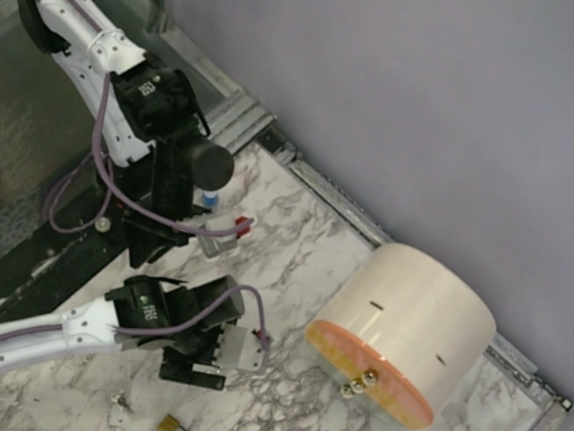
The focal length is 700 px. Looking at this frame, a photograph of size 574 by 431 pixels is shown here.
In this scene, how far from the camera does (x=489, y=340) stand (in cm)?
102.5

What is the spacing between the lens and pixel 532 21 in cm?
79.1

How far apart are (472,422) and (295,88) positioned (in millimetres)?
646

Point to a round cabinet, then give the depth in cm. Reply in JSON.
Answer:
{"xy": [402, 343], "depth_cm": 94.3}

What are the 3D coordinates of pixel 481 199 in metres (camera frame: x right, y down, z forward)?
(0.293, -0.023, 1.057)

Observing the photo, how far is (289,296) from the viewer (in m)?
1.212

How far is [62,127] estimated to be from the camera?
1.276 meters

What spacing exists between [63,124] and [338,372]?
668 mm

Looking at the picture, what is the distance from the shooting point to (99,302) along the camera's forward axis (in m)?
0.816

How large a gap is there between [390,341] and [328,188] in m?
0.440

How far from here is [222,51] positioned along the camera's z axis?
51.75 inches

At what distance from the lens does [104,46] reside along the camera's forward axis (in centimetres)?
86.7

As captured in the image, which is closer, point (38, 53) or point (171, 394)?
point (171, 394)

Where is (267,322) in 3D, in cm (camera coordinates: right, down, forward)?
(-3.3, 18.4, 119.0)

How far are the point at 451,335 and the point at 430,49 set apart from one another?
389 mm

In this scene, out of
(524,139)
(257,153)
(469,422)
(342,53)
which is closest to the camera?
(524,139)

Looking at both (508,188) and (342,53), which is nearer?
(508,188)

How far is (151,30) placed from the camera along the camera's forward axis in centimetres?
137.9
